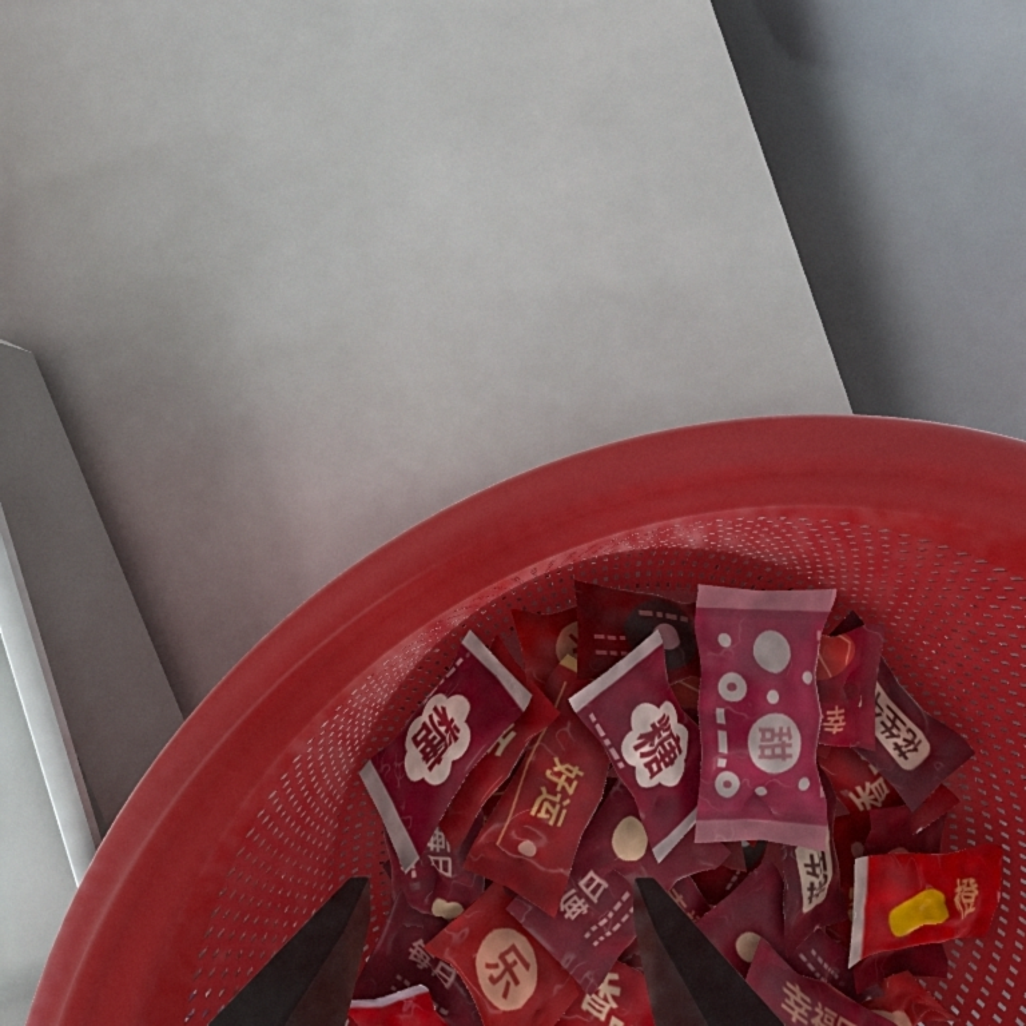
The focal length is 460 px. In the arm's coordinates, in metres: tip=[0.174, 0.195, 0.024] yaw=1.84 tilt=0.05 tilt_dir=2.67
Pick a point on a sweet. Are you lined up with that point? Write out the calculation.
Sweet: pixel (910, 910)
Where the gripper would land: (499, 732)
Error right in the image ≈ 0.165 m
Error up in the image ≈ -0.079 m
Image right, in the arm's axes = (cos(yaw), sin(yaw)) = (cos(1.84), sin(1.84)) = (-0.266, 0.964)
Image up, in the arm's axes = (-sin(yaw), cos(yaw)) = (-0.964, -0.266)
Move = error right × image right + error up × image up = 0.165 × (-0.266, 0.964) + (-0.079) × (-0.964, -0.266) = (0.032, 0.180) m
New position = tip + move = (0.174, 0.195) + (0.032, 0.180) = (0.206, 0.375) m
Length of the move = √(0.032² + 0.180²) = 0.183 m
Lined up (within 0.02 m)? 0.183 ≥ 0.02, so no
